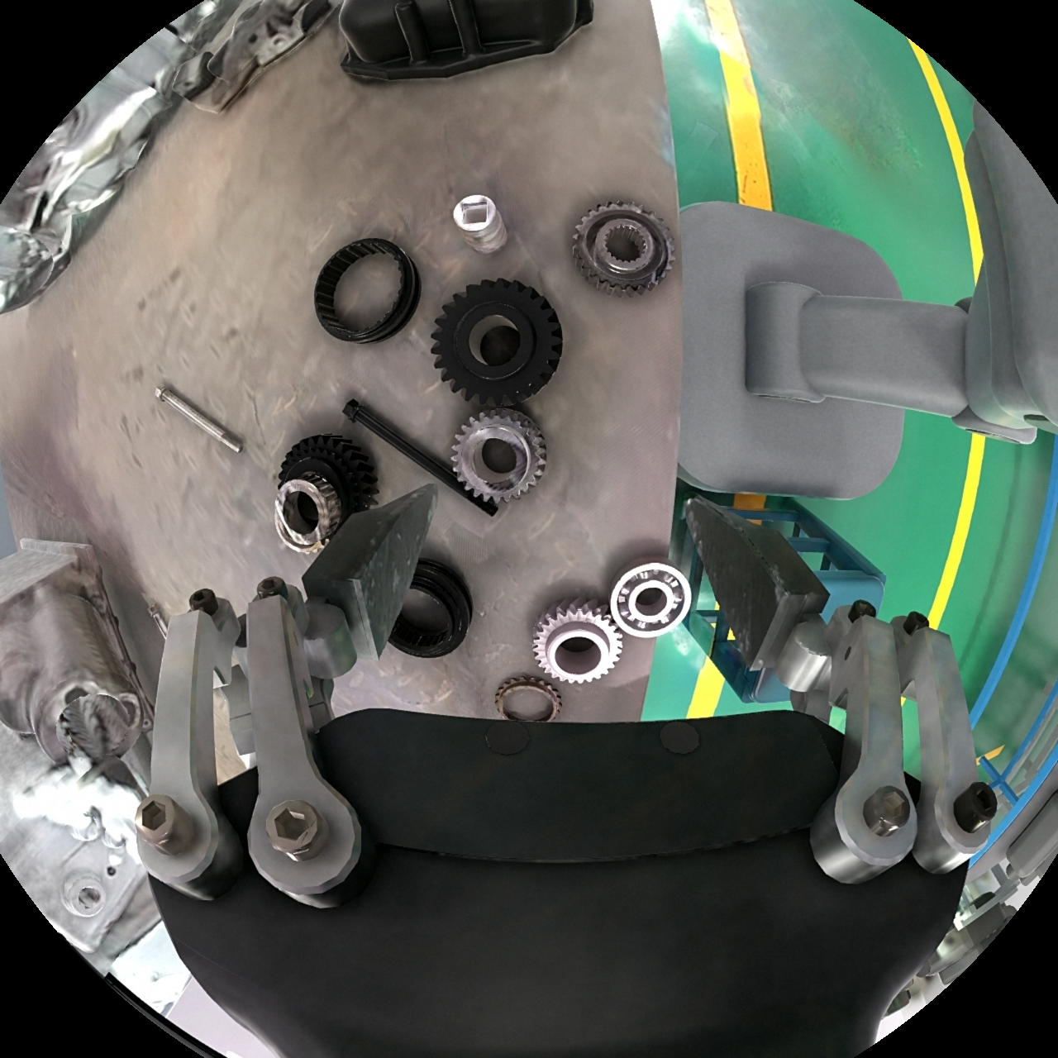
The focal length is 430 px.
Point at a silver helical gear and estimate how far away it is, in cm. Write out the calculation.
Position in the image: (518, 479)
Edges: (451, 456), (546, 456)
Size in the image = 546 - 451 = 95 px
Actual size ~ 5.4 cm
Distance from the camera = focal length * actual size / size in the image = 430 * 5.4 / 95 = 24.4 cm
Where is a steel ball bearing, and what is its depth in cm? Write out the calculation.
Position in the image: (659, 569)
Edges: (613, 617), (683, 575)
Size in the image = sqrt((683 - 613)**2 + (617 - 575)**2) = 82 px
Actual size ~ 5.1 cm
Distance from the camera = focal length * actual size / size in the image = 430 * 5.1 / 82 = 26.7 cm
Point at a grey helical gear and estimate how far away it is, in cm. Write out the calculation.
Position in the image: (570, 621)
Edges: (533, 656), (616, 623)
Size in the image = sqrt((616 - 533)**2 + (656 - 623)**2) = 89 px
Actual size ~ 5.8 cm
Distance from the camera = focal length * actual size / size in the image = 430 * 5.8 / 89 = 28.0 cm
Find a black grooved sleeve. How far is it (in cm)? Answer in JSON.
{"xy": [438, 576], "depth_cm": 25.6}
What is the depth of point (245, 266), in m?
0.22
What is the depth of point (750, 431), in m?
0.67
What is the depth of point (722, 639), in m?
0.77
